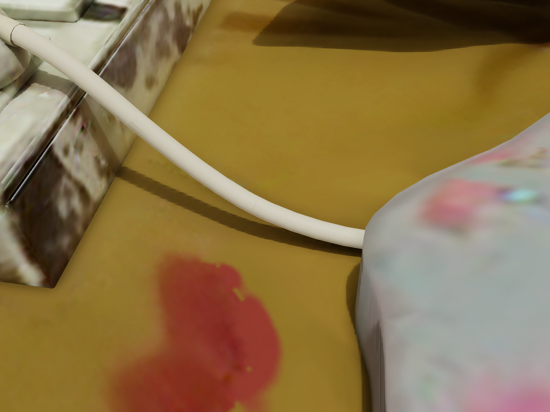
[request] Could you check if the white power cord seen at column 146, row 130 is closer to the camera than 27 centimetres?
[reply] Yes.
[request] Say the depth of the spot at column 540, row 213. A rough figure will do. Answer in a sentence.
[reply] That's 12 centimetres.
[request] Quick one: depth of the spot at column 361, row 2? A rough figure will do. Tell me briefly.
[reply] Close to 29 centimetres.
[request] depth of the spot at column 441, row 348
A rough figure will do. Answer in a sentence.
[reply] It's about 11 centimetres away.
